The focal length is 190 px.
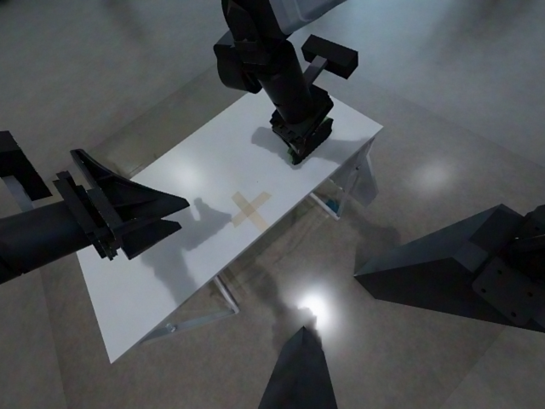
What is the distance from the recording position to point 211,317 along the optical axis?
2.576ft

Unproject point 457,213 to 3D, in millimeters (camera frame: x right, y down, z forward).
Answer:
(1022, 49, 1065)

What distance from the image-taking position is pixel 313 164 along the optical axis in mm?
482

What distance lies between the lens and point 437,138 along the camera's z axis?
1.256 m

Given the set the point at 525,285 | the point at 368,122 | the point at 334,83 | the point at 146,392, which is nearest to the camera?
the point at 525,285

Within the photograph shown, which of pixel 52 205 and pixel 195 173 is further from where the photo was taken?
pixel 195 173

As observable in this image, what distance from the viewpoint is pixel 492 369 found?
812 millimetres

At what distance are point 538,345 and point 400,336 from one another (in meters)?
0.534

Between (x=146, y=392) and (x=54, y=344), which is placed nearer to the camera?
(x=146, y=392)

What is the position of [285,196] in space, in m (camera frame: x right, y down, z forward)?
(0.032, -0.019, 0.461)

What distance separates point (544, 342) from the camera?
81.8cm

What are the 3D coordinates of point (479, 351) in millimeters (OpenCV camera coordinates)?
(899, 640, 840)

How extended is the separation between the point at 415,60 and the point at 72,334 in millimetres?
3075

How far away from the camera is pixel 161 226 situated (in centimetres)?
29.7

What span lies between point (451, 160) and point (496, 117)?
1.494 ft

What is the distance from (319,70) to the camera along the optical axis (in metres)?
0.296

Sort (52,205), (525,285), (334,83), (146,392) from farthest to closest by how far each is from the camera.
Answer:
(334,83), (146,392), (525,285), (52,205)

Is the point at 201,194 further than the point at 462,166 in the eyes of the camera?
No

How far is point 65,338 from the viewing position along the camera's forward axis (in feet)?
3.805

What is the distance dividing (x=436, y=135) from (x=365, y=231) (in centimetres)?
82.3

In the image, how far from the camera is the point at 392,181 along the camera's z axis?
1197 millimetres

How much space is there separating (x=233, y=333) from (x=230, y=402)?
277 mm

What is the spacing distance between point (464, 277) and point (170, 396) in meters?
1.339
